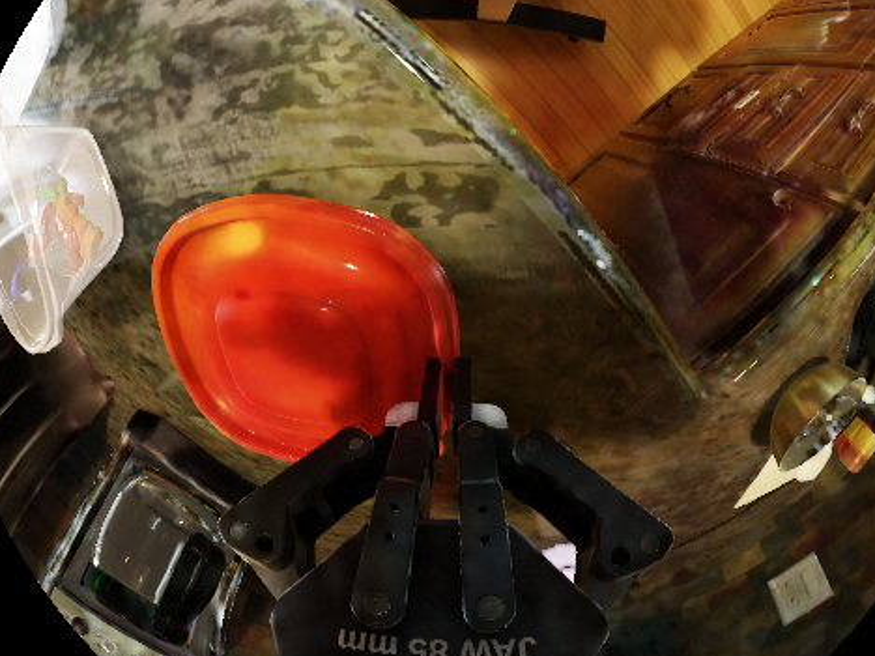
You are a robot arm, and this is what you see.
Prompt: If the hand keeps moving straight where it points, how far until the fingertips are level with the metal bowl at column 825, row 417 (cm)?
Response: 1.2 cm.

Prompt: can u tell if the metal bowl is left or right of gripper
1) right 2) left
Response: 1

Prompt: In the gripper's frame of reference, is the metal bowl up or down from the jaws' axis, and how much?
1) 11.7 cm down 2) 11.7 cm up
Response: 1

